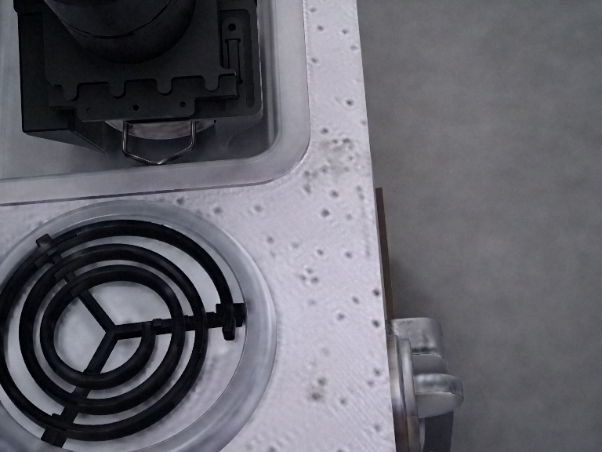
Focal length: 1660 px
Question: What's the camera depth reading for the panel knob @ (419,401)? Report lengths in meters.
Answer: Roughly 0.72 m.

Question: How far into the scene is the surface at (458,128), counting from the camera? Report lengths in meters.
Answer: 1.49 m from the camera.

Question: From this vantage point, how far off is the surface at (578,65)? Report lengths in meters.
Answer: The camera is 1.51 m from the surface at (578,65).

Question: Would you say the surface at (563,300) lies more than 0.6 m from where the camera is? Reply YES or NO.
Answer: YES

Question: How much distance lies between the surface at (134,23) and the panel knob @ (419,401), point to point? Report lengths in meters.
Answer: Close to 0.21 m.

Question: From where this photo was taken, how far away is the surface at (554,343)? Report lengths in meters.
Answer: 1.37 m.

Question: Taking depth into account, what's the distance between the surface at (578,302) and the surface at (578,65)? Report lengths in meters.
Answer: Roughly 0.25 m.

